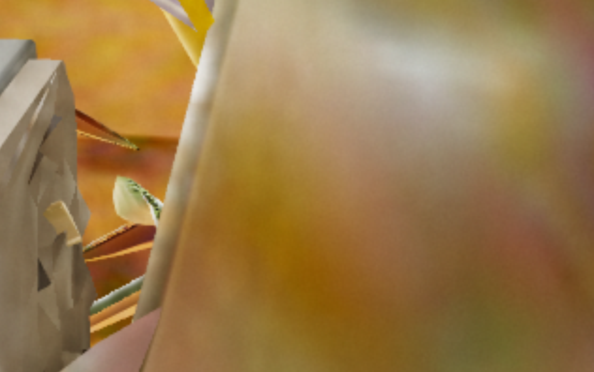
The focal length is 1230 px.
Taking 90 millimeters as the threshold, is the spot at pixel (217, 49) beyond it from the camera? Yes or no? no
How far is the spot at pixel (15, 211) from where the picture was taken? 63 millimeters
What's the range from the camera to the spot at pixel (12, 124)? 65 millimeters
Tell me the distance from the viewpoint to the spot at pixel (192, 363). 62 millimeters
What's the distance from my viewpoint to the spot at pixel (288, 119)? 61 millimeters
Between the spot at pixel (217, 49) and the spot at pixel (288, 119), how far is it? 9 millimeters
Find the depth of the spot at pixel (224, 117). 63 millimeters
